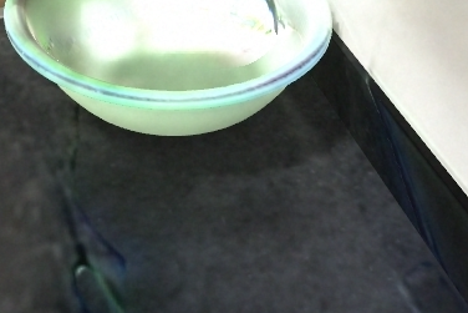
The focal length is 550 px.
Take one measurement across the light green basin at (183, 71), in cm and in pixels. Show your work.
Real size ≈ 25.8 cm
Edges: (7, 34), (331, 34)
Size in the image = 331 - 7 = 324 px
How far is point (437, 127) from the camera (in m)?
0.406
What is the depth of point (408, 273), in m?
0.408
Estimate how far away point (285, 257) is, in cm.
40.7
